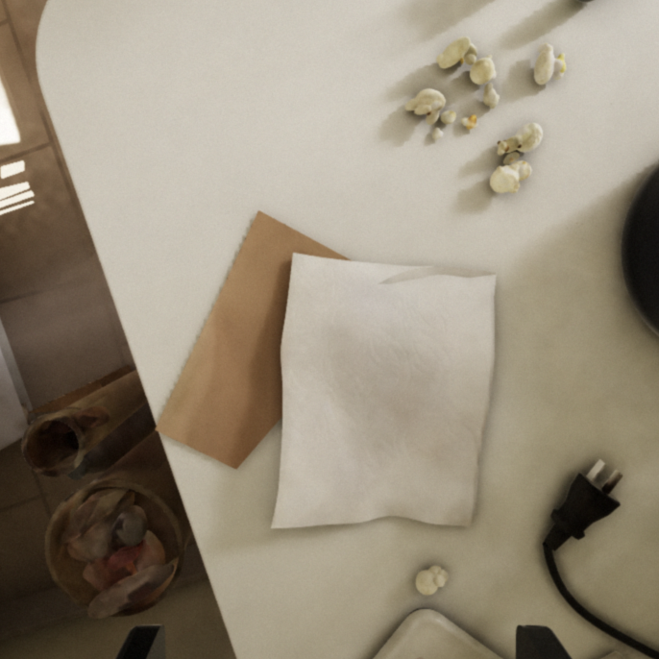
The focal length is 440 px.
Measured from the fingertips, the spot at pixel (249,92) is eleven inches away.
Compared with the fingertips, the black power cord near (589,500) sits off to the side by seven inches to the right.
Aiming the tool tip at the brown sheet near (247,334) without moving forward requires two inches to the left and two inches up.
Weighing the white napkin near (379,441) against the spot at pixel (604,23), the one closer to the hand is the white napkin near (379,441).
The off-center distance of the spot at pixel (485,32) from the gripper centerline is four inches to the right.
In the gripper frame, the vertical correction needed to align with the spot at pixel (485,32) is ten inches up.
Looking down the gripper's axis, the fingertips are behind the black power cord near (589,500) by seven inches.
The brown sheet near (247,334) lies ahead of the gripper tips, along the gripper axis, by seven inches.
